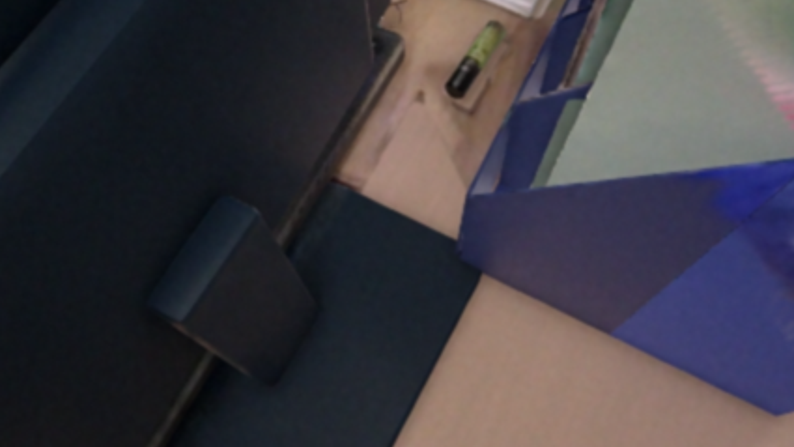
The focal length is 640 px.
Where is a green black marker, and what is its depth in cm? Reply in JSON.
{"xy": [454, 90], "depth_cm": 55.7}
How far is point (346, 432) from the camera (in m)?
0.45
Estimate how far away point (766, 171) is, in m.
0.26
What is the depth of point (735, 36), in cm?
30.3
